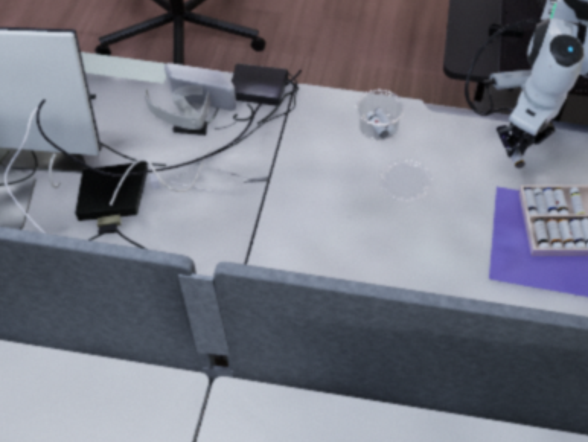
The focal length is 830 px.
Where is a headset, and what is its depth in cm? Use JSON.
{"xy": [182, 81], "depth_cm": 203.9}
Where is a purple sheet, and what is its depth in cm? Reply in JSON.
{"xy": [508, 247], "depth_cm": 186.1}
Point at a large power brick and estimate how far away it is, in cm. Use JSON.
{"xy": [261, 87], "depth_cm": 209.8}
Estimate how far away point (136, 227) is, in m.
1.866
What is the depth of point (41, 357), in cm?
166.8
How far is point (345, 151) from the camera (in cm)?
202.0
